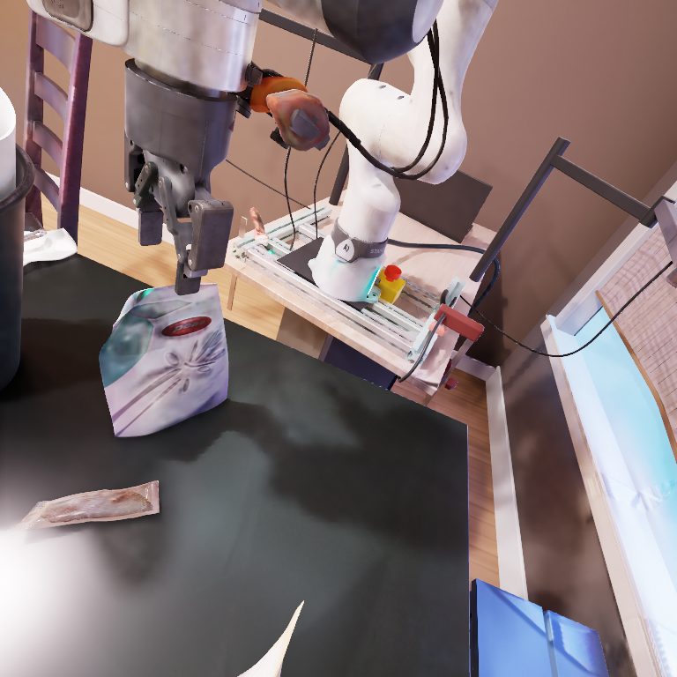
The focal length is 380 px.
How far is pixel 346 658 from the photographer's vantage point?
0.40 meters

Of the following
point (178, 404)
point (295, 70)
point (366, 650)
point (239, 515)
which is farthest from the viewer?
point (295, 70)

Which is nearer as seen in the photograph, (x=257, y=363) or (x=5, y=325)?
(x=5, y=325)

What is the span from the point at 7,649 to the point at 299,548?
0.27m

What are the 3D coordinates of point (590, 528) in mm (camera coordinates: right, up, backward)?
(697, -526, -1060)

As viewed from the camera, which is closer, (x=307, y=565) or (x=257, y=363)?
(x=307, y=565)

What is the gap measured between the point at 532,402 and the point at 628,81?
118.2cm

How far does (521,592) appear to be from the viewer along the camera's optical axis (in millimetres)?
1187

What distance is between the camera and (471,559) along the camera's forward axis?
133.5cm

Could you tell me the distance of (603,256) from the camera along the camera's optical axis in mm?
1552

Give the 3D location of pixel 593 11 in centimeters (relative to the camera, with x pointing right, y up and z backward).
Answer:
(80.6, 103.1, -120.7)

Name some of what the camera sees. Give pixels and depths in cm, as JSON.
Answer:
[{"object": "wrapped snack bar", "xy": [91, 502], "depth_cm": 41.2}, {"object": "dark purple chair", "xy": [53, 40], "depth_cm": 96.3}]

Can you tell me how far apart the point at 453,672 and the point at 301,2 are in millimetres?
643

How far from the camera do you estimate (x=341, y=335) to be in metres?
0.82

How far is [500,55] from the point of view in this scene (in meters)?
1.32

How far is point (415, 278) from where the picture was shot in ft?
3.63

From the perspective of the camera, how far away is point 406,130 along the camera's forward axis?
0.62 m

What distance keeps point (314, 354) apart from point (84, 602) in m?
0.62
